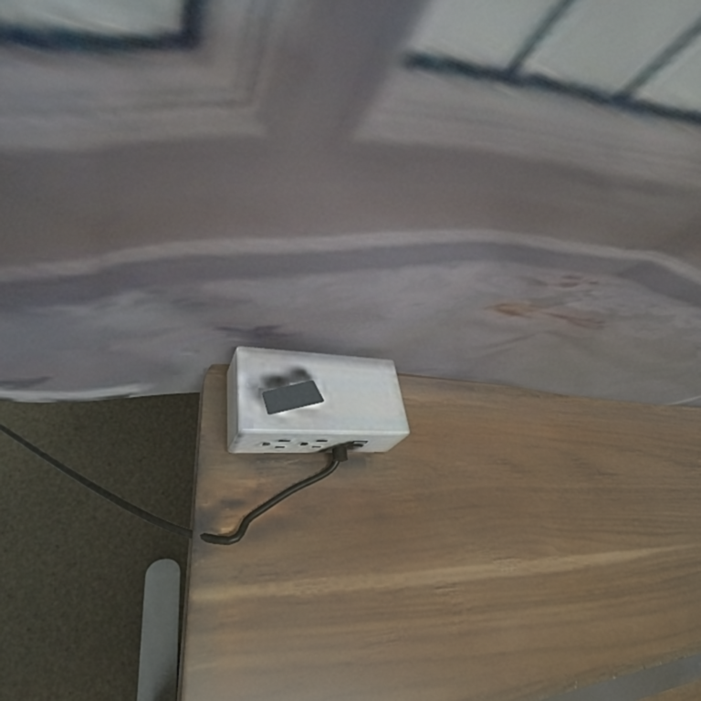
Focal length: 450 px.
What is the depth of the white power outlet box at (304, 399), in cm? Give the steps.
Actual size ~ 14.2 cm
Opposite edges: (227, 399), (402, 399)
Size in pixels = 402 - 227 = 175 px
Distance from the camera = focal length * actual size / size in pixels = 450 * 14.2 / 175 = 36.5 cm
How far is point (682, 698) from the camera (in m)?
0.394
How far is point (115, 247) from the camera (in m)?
0.239
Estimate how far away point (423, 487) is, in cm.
39.8
